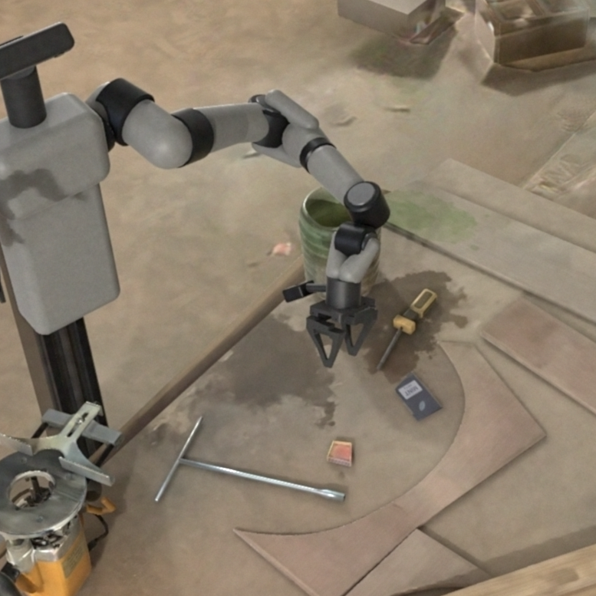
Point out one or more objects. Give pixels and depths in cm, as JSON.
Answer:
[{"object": "dark blue-grey packet", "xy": [421, 409], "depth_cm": 243.9}, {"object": "brown curved wooden offcut", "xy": [314, 571], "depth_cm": 220.5}, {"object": "brown plywood strip", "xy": [527, 340], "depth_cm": 253.1}, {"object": "grey board strip", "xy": [503, 237], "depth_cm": 274.1}]

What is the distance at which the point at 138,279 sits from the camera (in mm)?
3875

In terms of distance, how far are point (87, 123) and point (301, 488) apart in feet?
2.284

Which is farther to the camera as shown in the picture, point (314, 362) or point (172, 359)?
point (172, 359)

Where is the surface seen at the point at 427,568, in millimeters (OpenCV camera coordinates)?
(204, 425, 2191)

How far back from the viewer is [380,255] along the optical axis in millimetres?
2669

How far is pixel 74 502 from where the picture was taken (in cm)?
201.9

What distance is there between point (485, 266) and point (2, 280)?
170.7 cm

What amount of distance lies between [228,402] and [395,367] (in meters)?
0.308

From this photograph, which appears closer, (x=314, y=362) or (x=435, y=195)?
(x=314, y=362)

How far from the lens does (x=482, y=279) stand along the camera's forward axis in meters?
2.673

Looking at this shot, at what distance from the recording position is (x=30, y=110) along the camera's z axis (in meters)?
2.114

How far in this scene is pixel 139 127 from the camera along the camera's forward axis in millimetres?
2192

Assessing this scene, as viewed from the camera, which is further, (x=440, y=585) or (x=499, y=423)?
(x=499, y=423)

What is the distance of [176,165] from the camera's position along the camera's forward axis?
2199mm

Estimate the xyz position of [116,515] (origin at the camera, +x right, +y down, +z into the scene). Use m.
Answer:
(-0.303, 0.362, 2.313)

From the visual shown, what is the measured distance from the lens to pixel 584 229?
2.765 m

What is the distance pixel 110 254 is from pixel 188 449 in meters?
0.363
